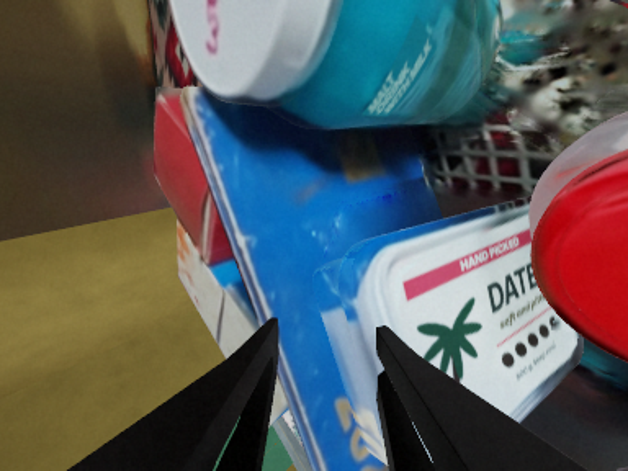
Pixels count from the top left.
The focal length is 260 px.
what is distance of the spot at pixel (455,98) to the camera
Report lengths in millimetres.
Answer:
161
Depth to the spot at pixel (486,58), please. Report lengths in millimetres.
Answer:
150
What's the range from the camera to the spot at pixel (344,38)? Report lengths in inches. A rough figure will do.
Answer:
3
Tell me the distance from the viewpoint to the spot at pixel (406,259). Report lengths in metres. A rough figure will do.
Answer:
0.10
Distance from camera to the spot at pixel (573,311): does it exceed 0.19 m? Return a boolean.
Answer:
false
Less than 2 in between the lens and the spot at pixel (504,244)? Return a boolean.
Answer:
false
